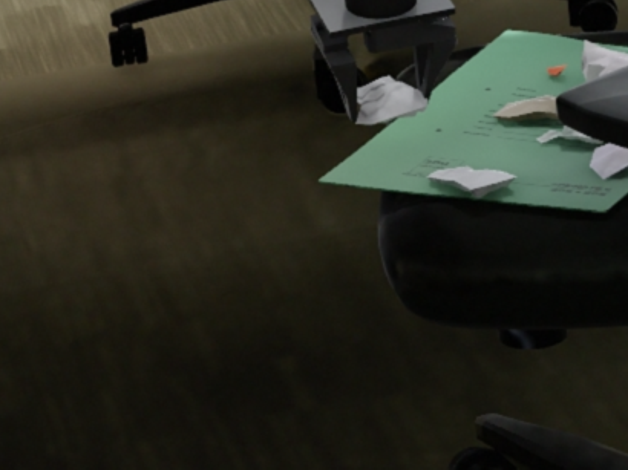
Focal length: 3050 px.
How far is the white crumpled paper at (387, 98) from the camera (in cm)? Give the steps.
Physical span ≈ 4.8 cm
Edge pixels: (361, 104), (420, 91)
Span in pixels = sqrt((420 - 361)^2 + (104 - 91)^2) = 60 px
Distance = focal length * physical span / span in pixels = 3050 * 4.8 / 60 = 244.0 cm
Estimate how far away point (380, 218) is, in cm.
249.9
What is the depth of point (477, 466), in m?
2.980
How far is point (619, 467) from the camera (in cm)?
275.9
